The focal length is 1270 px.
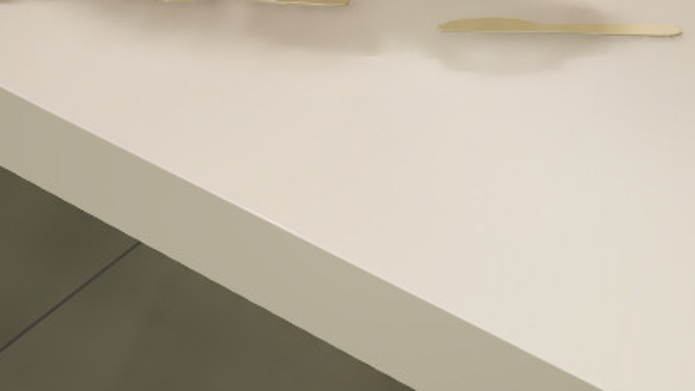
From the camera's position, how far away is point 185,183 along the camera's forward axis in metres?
0.716

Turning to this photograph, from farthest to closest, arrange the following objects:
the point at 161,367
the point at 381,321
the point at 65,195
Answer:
the point at 161,367, the point at 65,195, the point at 381,321

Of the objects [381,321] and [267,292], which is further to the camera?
[267,292]

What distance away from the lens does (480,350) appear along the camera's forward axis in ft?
2.079

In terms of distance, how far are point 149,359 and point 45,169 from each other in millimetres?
910

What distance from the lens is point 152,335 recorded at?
1715 mm

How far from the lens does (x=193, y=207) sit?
72.4 centimetres

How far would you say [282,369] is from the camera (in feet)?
5.461

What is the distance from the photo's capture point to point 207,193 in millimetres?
708

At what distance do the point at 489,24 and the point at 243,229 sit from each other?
0.231 metres

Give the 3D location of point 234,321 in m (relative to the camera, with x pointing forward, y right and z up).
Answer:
(1.731, -0.153, -0.172)

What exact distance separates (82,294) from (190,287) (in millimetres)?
148

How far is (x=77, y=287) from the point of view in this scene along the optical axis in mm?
1786

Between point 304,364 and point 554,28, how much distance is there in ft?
3.060

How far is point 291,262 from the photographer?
2.277ft

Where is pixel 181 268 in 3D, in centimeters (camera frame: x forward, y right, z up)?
(181.2, -23.5, -10.5)

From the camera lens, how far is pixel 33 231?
6.157 feet

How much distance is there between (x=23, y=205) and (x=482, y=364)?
1398 mm

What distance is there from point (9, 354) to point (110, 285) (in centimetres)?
17.1

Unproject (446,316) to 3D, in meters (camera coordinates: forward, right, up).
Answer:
(0.636, 0.050, -0.061)

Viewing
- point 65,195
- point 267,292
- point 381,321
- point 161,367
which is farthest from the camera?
point 161,367

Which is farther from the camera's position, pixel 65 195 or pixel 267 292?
pixel 65 195
